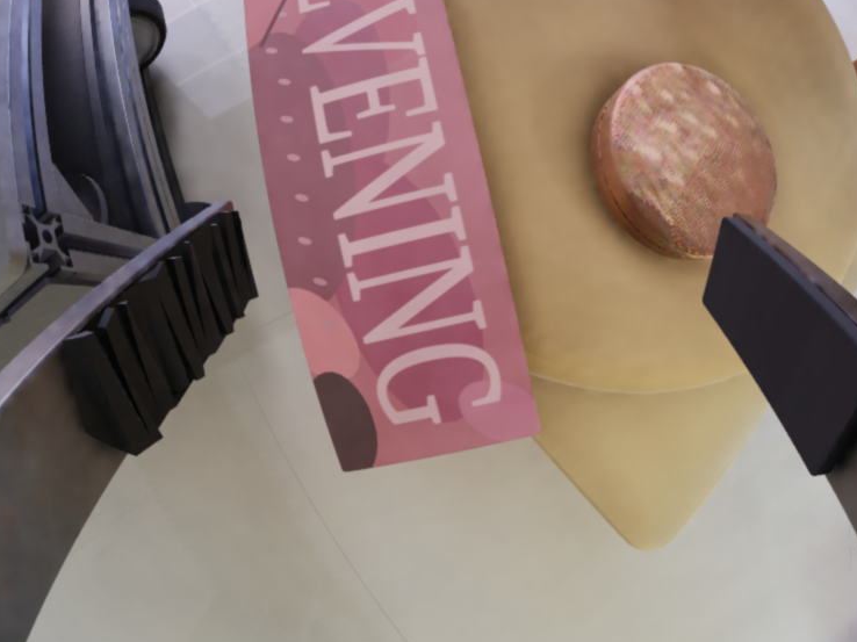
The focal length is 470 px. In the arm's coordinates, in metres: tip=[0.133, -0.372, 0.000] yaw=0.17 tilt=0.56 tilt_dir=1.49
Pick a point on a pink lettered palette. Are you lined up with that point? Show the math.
Pink lettered palette: pixel (331, 43)
Going straight down, the gripper lands at: (456, 270)
Gap right in the picture: about -0.043 m
Gap up in the picture: about 0.071 m
Picture right, in the arm's axes = (cos(yaw), sin(yaw)) = (cos(0.17), sin(0.17)) = (0.986, 0.169)
Picture up, in the arm's axes = (-sin(yaw), cos(yaw)) = (-0.169, 0.986)
Move = gap right * picture right + gap up * picture up = -0.043 * (0.986, 0.169) + 0.071 * (-0.169, 0.986) = (-0.054, 0.063) m
Target = tip + move = (0.133, -0.372) + (-0.054, 0.063) = (0.079, -0.309) m
Distance to move = sqrt((-0.054)^2 + 0.063^2) = 0.083 m
Lined up (within 0.02 m)? 0.083 >= 0.02, so no
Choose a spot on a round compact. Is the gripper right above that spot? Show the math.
Round compact: pixel (696, 144)
Going straight down, the gripper lands at: (456, 270)
Gap right in the picture: about 0.078 m
Gap up in the picture: about 0.047 m
Picture right, in the arm's axes = (cos(yaw), sin(yaw)) = (cos(0.17), sin(0.17)) = (0.986, 0.169)
Picture up, in the arm's axes = (-sin(yaw), cos(yaw)) = (-0.169, 0.986)
Move = gap right * picture right + gap up * picture up = 0.078 * (0.986, 0.169) + 0.047 * (-0.169, 0.986) = (0.069, 0.060) m
Target = tip + move = (0.133, -0.372) + (0.069, 0.060) = (0.202, -0.312) m
Distance to move = sqrt(0.069^2 + 0.060^2) = 0.091 m
Lined up (within 0.02 m)? 0.091 >= 0.02, so no
